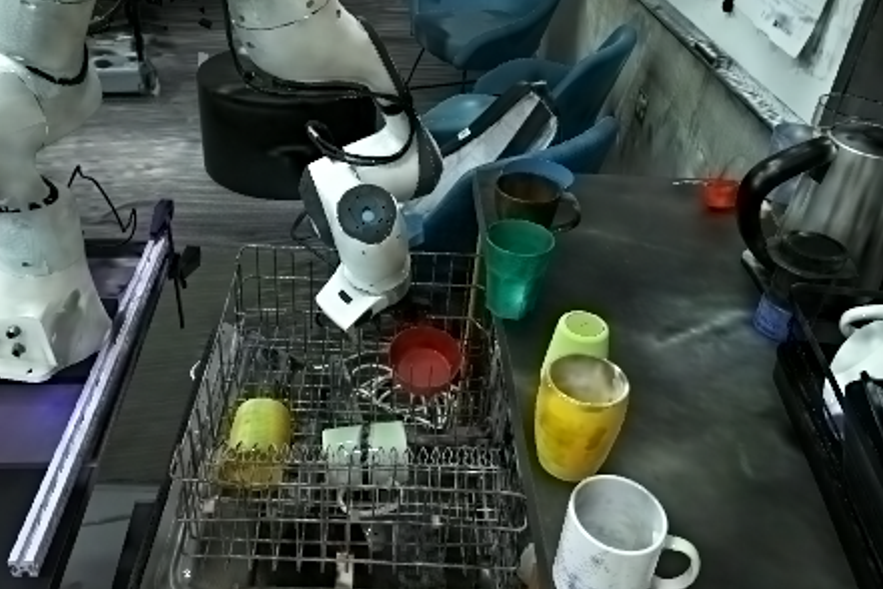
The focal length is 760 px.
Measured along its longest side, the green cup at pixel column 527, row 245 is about 5.1 inches.
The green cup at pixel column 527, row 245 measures 3.0 inches across.
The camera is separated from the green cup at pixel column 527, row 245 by 40.6 inches.
